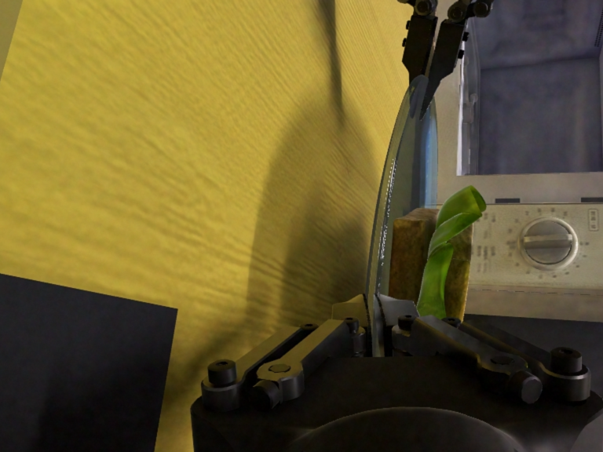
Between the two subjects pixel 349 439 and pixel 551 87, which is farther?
pixel 551 87

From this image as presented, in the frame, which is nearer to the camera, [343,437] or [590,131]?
[343,437]

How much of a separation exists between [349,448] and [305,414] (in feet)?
0.10

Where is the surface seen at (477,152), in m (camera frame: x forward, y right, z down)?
(0.793, 0.273, -0.113)

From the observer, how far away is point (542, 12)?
0.71m

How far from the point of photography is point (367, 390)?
0.12 meters

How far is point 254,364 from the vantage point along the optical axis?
12.7 cm

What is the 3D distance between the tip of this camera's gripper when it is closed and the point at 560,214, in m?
0.32

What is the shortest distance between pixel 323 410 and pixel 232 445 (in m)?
0.02

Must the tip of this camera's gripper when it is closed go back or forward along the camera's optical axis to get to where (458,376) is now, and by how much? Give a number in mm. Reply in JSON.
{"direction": "back", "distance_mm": 105}

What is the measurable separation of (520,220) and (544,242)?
36mm

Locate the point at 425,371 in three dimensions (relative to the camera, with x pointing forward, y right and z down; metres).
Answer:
(0.131, 0.032, 0.037)

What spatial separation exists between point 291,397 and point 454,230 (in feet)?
0.54

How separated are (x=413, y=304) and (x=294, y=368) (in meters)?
0.08

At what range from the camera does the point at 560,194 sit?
504mm

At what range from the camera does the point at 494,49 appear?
0.79 metres

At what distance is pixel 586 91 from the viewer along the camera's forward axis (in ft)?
2.51

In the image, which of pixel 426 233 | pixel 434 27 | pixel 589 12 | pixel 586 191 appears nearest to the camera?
pixel 426 233

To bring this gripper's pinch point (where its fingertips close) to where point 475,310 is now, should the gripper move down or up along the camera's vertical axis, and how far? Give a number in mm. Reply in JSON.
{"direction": "down", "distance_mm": 82}

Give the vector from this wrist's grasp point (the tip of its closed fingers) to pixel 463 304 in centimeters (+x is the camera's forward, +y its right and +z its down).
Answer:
(1.7, 4.8, 0.5)

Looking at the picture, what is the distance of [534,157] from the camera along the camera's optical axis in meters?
0.78

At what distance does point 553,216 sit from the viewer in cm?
46.9

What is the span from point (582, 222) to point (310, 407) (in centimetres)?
42.7

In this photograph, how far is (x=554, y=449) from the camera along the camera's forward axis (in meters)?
0.10

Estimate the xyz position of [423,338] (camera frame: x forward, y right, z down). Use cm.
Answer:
(14.7, 3.5, 3.2)

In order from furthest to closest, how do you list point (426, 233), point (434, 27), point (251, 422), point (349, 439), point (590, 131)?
point (590, 131)
point (434, 27)
point (426, 233)
point (251, 422)
point (349, 439)

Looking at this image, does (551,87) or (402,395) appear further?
(551,87)
